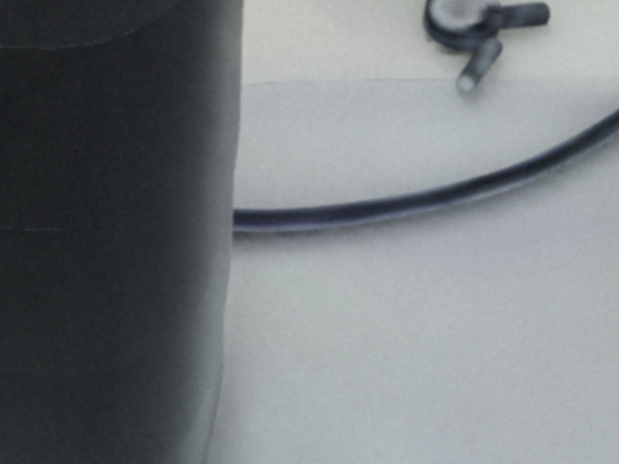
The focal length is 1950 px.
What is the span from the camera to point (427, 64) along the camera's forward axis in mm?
457

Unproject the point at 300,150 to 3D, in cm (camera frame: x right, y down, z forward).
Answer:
(-0.2, -1.8, 44.1)

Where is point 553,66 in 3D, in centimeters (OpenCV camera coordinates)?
(5.6, -3.8, 45.9)

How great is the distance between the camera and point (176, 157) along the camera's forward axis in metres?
0.280

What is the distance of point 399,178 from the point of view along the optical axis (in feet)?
1.438

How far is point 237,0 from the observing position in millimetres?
296

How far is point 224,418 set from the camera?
40.0cm

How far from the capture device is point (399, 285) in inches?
16.60

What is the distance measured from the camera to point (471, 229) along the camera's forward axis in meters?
0.431

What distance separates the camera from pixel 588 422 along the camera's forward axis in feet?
1.328

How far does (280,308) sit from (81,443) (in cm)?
9.4

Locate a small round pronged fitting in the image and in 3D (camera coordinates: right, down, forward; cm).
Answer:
[476,23], at (3.8, -4.8, 45.7)

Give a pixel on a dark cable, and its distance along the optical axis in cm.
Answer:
(593, 137), 44.2 cm
